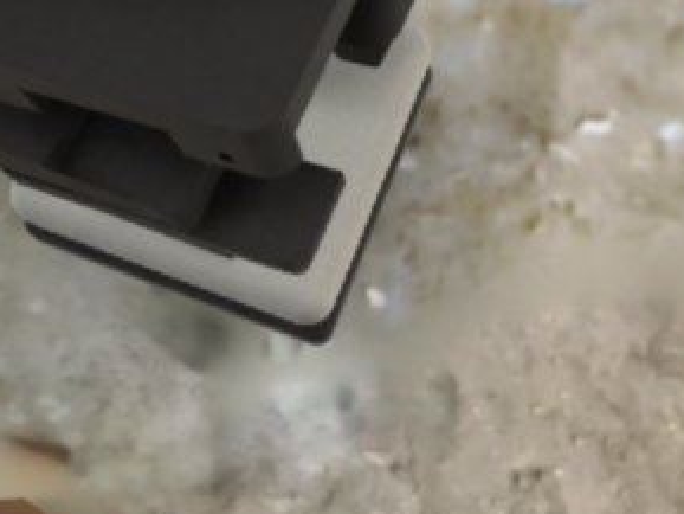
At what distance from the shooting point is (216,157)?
9.9 centimetres

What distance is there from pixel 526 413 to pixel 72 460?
686mm

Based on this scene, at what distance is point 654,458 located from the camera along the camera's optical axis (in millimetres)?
959

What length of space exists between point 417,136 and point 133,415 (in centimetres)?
64.8

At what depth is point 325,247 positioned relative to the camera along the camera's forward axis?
0.850 metres

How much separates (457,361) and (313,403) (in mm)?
233

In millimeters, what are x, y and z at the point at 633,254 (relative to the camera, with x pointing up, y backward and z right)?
(1, -1058, 471)

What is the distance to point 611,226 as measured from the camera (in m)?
1.074

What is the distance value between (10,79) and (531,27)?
1.225m

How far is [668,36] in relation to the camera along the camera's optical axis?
1193 millimetres

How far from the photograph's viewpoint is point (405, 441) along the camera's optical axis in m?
0.964

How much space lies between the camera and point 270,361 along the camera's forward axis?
100.1cm

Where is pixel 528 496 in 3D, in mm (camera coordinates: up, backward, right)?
(-353, -941, 275)

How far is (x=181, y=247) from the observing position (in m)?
0.849

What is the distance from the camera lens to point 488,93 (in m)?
1.153

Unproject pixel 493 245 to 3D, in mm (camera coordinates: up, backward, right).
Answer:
(17, -1063, 246)
